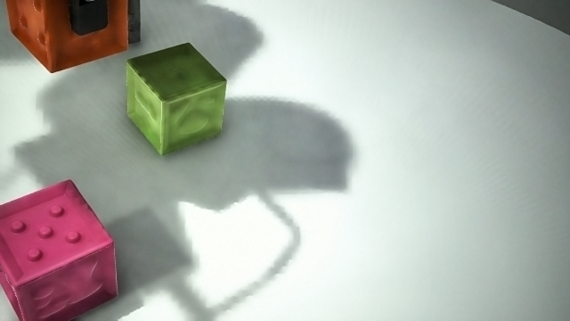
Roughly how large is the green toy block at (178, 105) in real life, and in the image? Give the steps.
Actual span: about 7.4 cm
Opposite edges: (163, 49), (190, 145)
Apparent span = sqrt((190 - 163)^2 + (145 - 49)^2) = 100 px
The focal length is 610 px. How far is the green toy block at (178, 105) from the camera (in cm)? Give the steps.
Depth = focal length * actual span / apparent span = 610 * 7.4 / 100 = 45.1 cm
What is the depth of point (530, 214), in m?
0.472
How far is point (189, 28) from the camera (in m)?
0.575
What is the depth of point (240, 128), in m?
0.486
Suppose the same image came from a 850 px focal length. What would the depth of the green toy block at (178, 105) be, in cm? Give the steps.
Depth = focal length * actual span / apparent span = 850 * 7.4 / 100 = 62.9 cm
